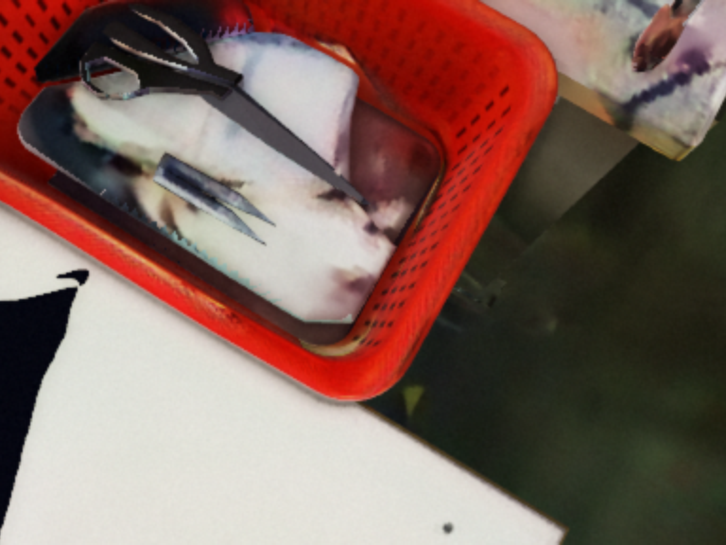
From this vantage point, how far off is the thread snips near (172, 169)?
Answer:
Approximately 63.4 centimeters.
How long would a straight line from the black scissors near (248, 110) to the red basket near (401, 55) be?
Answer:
Approximately 12.8 centimeters.
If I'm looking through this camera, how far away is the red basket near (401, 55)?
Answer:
Approximately 64.8 centimeters.
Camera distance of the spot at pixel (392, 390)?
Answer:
Approximately 133.1 centimeters.
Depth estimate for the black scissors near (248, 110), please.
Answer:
Approximately 65.2 centimeters.
